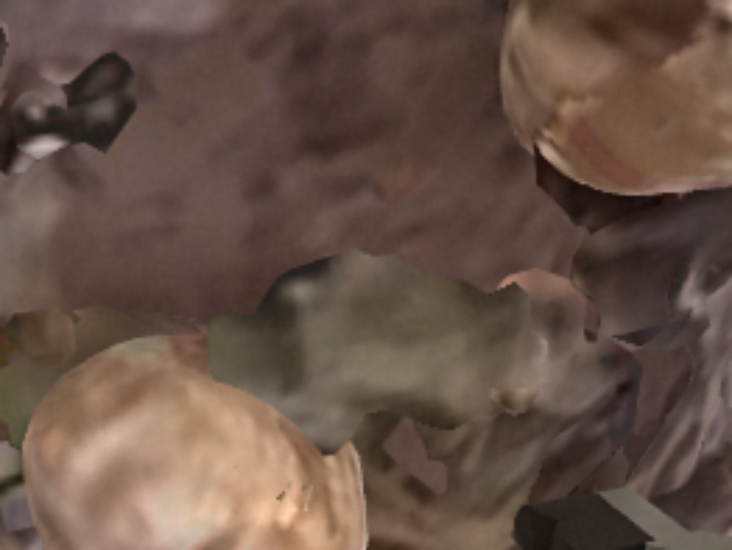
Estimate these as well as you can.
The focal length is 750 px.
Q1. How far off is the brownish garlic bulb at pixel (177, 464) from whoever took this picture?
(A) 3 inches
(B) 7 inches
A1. A

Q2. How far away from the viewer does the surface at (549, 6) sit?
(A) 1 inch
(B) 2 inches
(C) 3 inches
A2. C

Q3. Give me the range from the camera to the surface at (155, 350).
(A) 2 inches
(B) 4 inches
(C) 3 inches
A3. B

